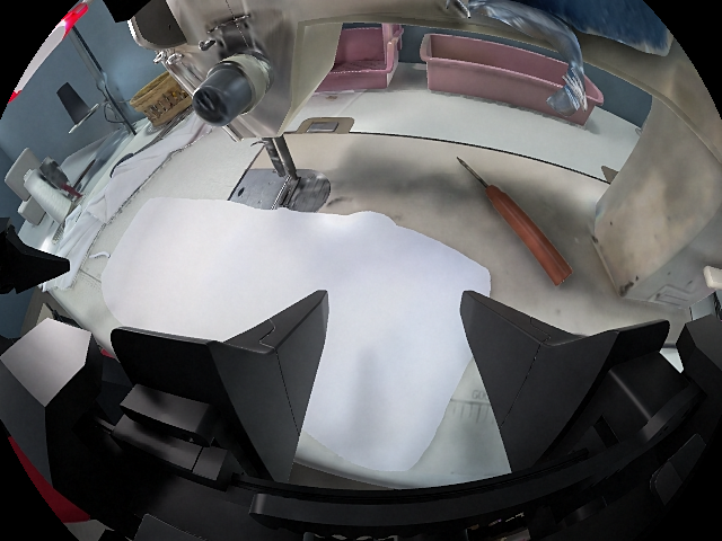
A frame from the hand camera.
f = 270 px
[INFO] the surface at column 440, row 53 side relative to gripper (left/right): right
[INFO] the white cloth @ column 133, row 176 left-right offset from the gripper axis: left 0.345 m
[INFO] the grey sewing machine slide plate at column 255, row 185 approach depth from the fingertips: 0.145 m
[INFO] distance, fingertips to the surface at column 227, row 238: 0.161 m
[INFO] axial distance tip to the white cloth @ column 133, row 176: 0.198 m
[INFO] the grey sewing machine slide plate alignment move from the gripper axis: left 0.117 m, up 0.040 m
